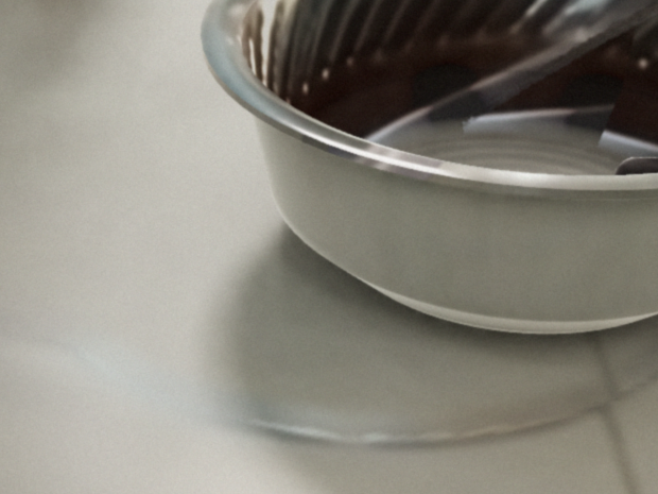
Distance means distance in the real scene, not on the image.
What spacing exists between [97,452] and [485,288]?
9.5cm

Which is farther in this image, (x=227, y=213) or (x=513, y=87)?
(x=513, y=87)

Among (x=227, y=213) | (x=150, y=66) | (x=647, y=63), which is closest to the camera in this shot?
(x=227, y=213)

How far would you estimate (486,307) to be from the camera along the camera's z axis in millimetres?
319

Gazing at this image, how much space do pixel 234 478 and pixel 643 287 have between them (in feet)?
0.339

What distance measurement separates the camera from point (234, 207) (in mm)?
396

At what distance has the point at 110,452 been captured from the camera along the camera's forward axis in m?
0.301

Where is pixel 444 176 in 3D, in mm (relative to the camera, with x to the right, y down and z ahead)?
(24, -15, 286)

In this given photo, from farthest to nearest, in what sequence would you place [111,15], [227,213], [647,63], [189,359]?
[111,15]
[647,63]
[227,213]
[189,359]

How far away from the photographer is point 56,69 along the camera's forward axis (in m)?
0.477

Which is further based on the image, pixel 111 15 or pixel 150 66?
pixel 111 15

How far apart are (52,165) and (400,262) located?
142 millimetres

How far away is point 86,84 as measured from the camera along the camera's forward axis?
466 millimetres

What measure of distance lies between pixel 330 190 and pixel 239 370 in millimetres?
49

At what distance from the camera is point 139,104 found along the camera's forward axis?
0.453 metres

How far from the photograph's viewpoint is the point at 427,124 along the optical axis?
428 mm

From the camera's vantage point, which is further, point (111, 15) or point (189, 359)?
point (111, 15)

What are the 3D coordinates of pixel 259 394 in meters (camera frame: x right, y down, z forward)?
(-0.016, 0.035, 0.320)

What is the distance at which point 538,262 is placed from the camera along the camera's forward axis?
30.7cm

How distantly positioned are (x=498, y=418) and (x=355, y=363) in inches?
1.51

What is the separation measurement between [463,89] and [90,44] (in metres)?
0.145

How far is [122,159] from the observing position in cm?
42.0

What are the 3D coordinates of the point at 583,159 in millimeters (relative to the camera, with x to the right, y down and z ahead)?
(77, -27, 419)
